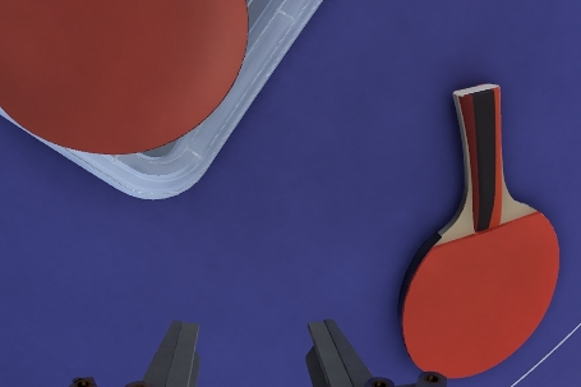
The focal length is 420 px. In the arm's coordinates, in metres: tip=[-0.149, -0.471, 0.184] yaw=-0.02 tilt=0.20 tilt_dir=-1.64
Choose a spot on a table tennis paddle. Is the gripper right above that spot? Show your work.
Table tennis paddle: at (505, 280)
Spot straight below the gripper: (249, 240)
Offset right in the picture ≈ 0.205 m
Offset up in the picture ≈ -0.033 m
Picture right, in the arm's axes = (cos(yaw), sin(yaw)) = (cos(-0.02), sin(-0.02)) = (1.000, -0.020)
Picture up, in the arm's axes = (-sin(yaw), cos(yaw)) = (0.020, 1.000)
Move = offset right · picture right + offset up · picture up = 0.205 · (1.000, -0.020) + (-0.033) · (0.020, 1.000) = (0.204, -0.037) m
Target = tip + move = (-0.149, -0.471) + (0.204, -0.037) = (0.055, -0.508) m
Distance to move = √(0.204² + (-0.037)²) = 0.207 m
Lined up (within 0.02 m)? 0.207 ≥ 0.02, so no
